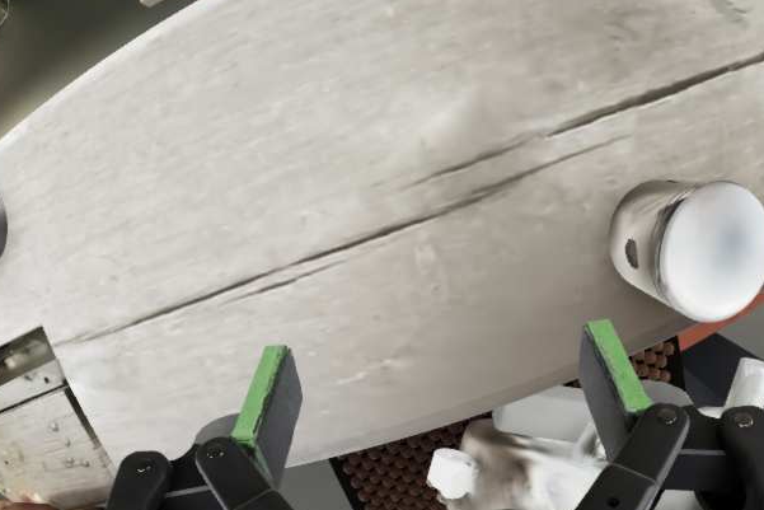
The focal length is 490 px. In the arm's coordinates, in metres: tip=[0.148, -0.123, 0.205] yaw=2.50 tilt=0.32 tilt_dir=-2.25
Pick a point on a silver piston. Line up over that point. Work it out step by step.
Silver piston: at (718, 265)
Spot straight below the gripper: (433, 266)
Offset right in the image: about 0.131 m
Offset up in the image: about 0.002 m
Image right, in the arm's axes = (cos(yaw), sin(yaw)) = (cos(2.50), sin(2.50)) = (-0.801, 0.598)
Image up, in the arm's axes = (-sin(yaw), cos(yaw)) = (-0.598, -0.801)
Move = offset right * image right + offset up * image up = 0.131 * (-0.801, 0.598) + 0.002 * (-0.598, -0.801) = (-0.106, 0.077) m
Target = tip + move = (0.148, -0.123) + (-0.106, 0.077) = (0.042, -0.046) m
Length of the move = sqrt((-0.106)^2 + 0.077^2) = 0.131 m
Lined up before the move (within 0.02 m)? 0.131 >= 0.02, so no
